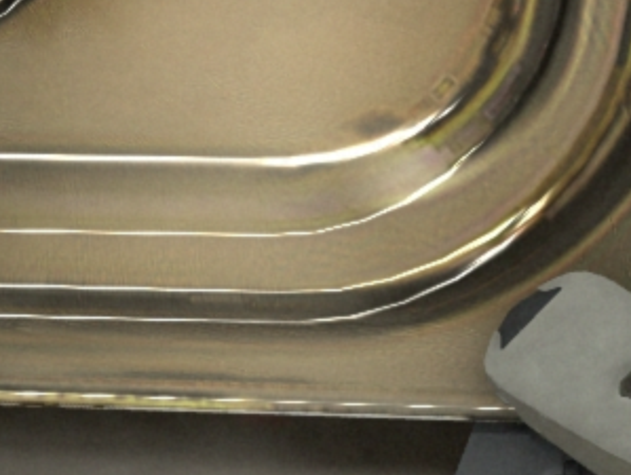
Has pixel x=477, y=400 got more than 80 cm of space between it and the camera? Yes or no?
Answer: No
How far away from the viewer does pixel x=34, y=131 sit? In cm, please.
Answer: Approx. 61.4 cm
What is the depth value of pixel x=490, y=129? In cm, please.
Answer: Approx. 60.3 cm
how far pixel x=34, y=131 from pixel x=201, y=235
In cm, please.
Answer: Approx. 2.8 cm
